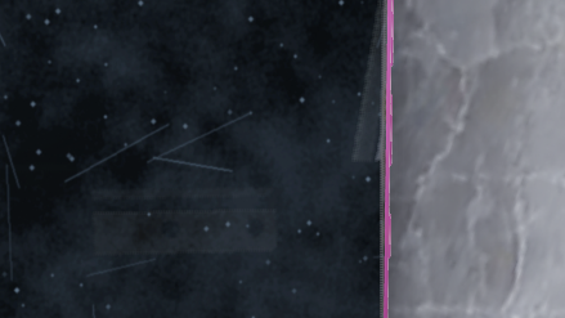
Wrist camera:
Compute the depth difference, the spot at (x=545, y=290) minus the spot at (x=202, y=269). Answer in cm. Tell me briefly.
The gap is 4.7cm.
The spot at (x=422, y=289) is how far from the camera? Answer in cm. Tell me briefly.
It's 24.8cm away.
When you look at this picture and think about how far things are from the camera, which would you say is nearer, the spot at (x=539, y=113) or the spot at (x=72, y=88)? Tell me briefly.
The spot at (x=72, y=88), it seems.
In this image, is the spot at (x=518, y=80) over 53cm away from the camera? (Y/N)
N.
